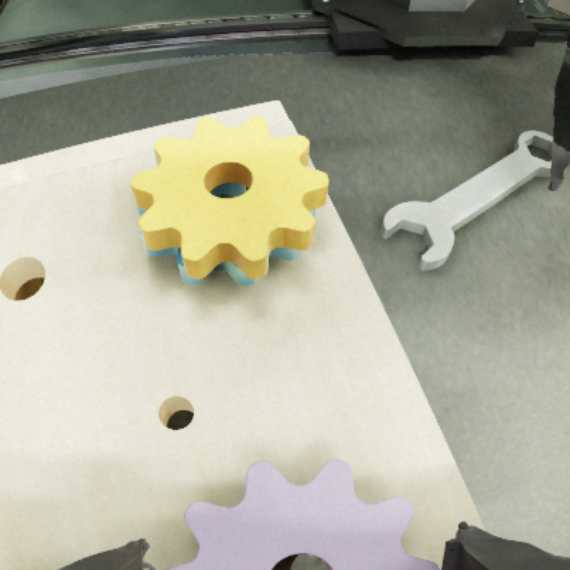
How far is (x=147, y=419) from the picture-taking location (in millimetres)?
125

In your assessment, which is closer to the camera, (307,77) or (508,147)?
(508,147)

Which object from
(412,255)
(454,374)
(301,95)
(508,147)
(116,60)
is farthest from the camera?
(116,60)

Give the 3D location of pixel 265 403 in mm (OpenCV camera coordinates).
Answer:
(-5, 29, 128)

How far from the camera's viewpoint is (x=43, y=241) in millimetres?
151

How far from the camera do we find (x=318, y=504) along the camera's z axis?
0.101m

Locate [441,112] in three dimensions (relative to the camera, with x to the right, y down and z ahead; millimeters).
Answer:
(119, -127, 370)

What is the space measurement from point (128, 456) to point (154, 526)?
1.9cm

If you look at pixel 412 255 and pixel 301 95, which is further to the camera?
pixel 301 95

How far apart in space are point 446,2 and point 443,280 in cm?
24.7

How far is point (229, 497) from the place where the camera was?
116 millimetres

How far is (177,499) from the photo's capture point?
11.5cm

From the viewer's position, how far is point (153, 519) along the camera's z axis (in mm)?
112

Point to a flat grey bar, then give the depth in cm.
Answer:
(440, 224), 30.3 cm

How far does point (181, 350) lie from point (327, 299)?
41mm

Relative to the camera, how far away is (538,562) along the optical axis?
0.074 metres

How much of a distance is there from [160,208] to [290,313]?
0.044m

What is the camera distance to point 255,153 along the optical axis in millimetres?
145

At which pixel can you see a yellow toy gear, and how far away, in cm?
(277, 190), 13.9 cm
